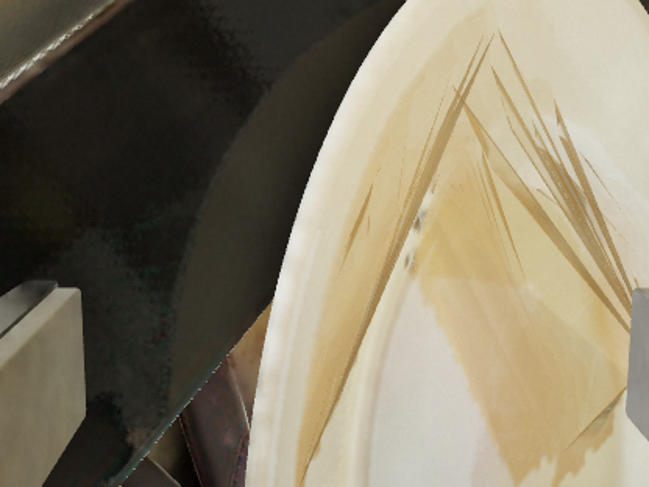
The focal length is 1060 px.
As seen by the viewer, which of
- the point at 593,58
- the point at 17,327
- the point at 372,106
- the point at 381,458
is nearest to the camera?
the point at 17,327

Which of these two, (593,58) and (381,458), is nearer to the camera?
(381,458)

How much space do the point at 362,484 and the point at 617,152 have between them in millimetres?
143

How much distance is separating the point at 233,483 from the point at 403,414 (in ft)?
0.410

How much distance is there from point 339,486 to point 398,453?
38 mm

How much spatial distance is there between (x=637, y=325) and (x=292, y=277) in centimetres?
5.9

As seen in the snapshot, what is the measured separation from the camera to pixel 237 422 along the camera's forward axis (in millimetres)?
352

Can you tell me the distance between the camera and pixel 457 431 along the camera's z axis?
0.257 m

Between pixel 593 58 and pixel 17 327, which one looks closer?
pixel 17 327

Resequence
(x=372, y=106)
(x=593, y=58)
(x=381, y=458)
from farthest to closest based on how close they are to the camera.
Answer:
1. (x=593, y=58)
2. (x=381, y=458)
3. (x=372, y=106)

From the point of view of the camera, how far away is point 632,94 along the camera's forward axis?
311 millimetres

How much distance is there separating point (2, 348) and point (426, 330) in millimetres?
149

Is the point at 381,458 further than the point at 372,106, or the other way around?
the point at 381,458

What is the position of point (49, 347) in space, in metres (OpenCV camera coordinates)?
(-0.031, 0.012, 0.119)

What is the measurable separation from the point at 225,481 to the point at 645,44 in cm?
18.8

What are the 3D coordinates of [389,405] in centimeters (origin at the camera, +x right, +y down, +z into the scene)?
(1.4, 3.6, 23.2)

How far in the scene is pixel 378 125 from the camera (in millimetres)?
198

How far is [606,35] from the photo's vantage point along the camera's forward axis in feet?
0.956

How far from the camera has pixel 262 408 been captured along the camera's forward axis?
16.7cm

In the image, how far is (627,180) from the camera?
32.1 centimetres

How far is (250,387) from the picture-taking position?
1.218 ft

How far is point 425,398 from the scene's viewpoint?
244mm

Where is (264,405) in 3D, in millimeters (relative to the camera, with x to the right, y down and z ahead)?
(-10, 26, 167)
